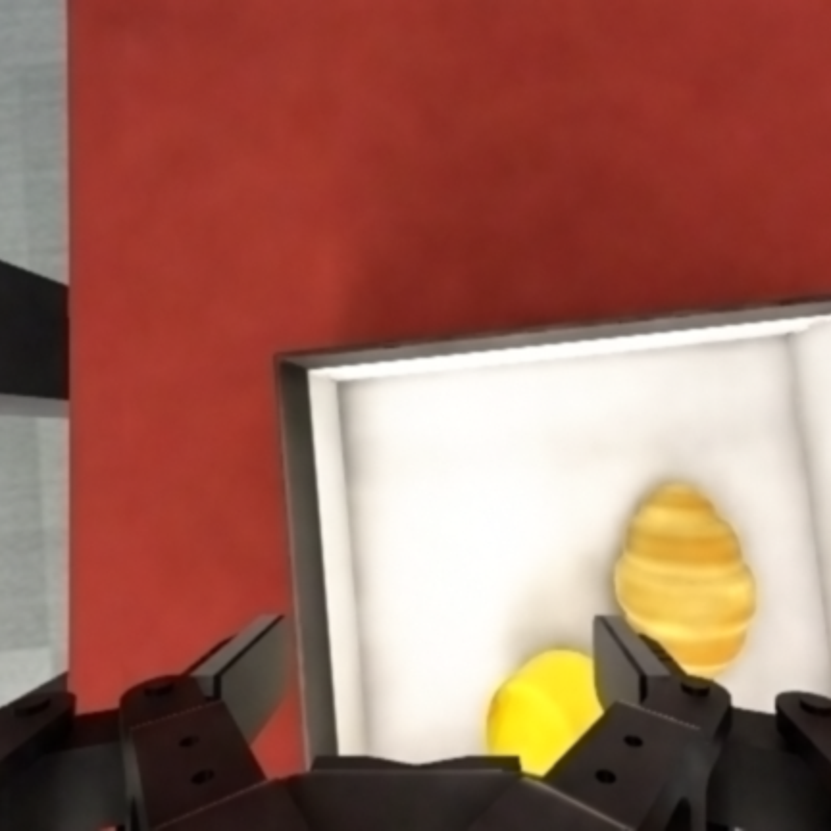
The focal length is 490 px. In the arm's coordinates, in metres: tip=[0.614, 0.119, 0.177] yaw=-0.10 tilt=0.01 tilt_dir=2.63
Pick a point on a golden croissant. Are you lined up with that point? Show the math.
Golden croissant: pixel (691, 593)
Where the gripper would land: (459, 548)
Offset right in the picture ≈ 0.105 m
Offset up in the picture ≈ -0.011 m
Picture right, in the arm's axes = (cos(yaw), sin(yaw)) = (cos(-0.10), sin(-0.10)) = (0.995, -0.100)
Picture up, in the arm's axes = (-sin(yaw), cos(yaw)) = (0.100, 0.995)
Move = offset right × picture right + offset up × picture up = 0.105 × (0.995, -0.100) + (-0.011) × (0.100, 0.995) = (0.103, -0.021) m
New position = tip + move = (0.614, 0.119) + (0.103, -0.021) = (0.717, 0.098) m
Distance to move = √(0.103² + (-0.021)²) = 0.105 m
Lined up (within 0.02 m)? 0.105 ≥ 0.02, so no
